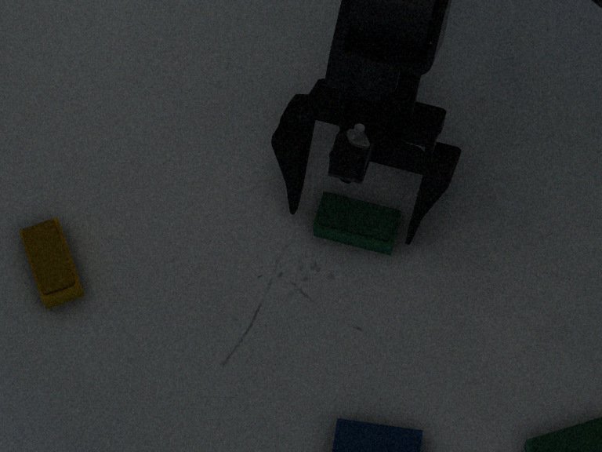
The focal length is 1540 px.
| the yellow brick located at (x=45, y=242) / the surface at (x=16, y=322) distance | 7 cm |
| sensor-to-yellow brick located at (x=45, y=242) distance | 120 cm |
| d(the surface at (x=192, y=333), the surface at (x=47, y=264)) | 12 cm |
| the surface at (x=96, y=348) depth | 119 cm |
| the surface at (x=96, y=348) distance from the surface at (x=85, y=2) | 31 cm |
| the surface at (x=16, y=322) z distance from camera | 120 cm |
